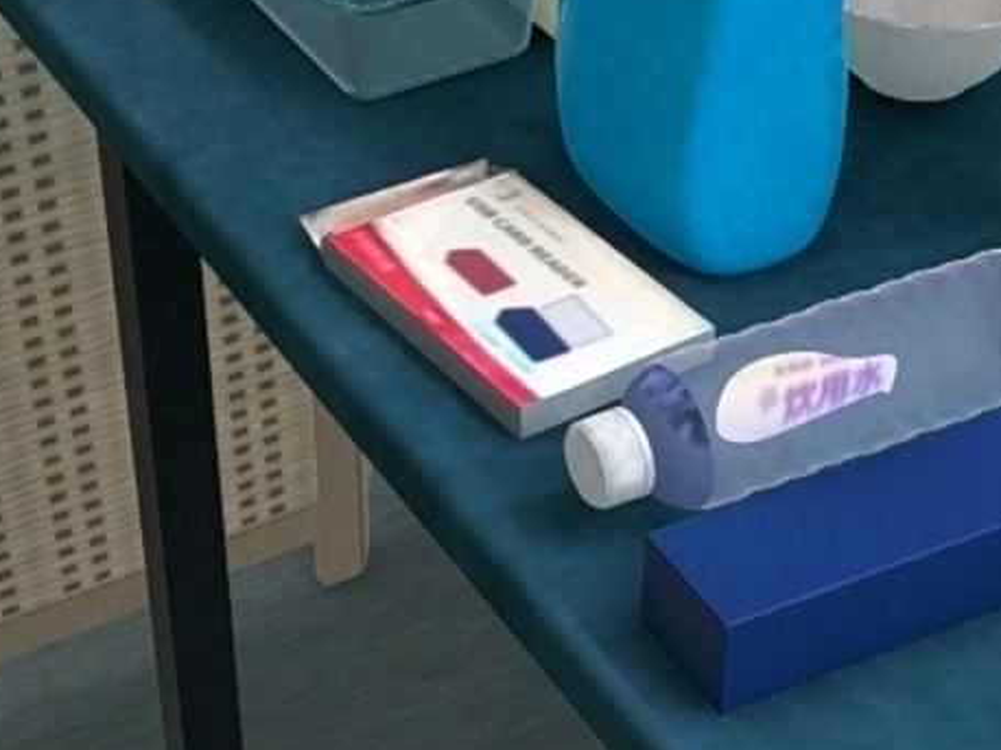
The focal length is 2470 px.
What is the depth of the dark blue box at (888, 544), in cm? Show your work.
True span: about 6.3 cm
Opposite edges: (859, 459), (922, 640)
Span in pixels = sqrt((922 - 859)^2 + (640 - 459)^2) = 192 px
Depth = focal length * true span / span in pixels = 2470 * 6.3 / 192 = 81.0 cm
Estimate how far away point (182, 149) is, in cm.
103.1
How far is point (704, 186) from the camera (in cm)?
94.4
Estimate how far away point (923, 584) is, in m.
0.793
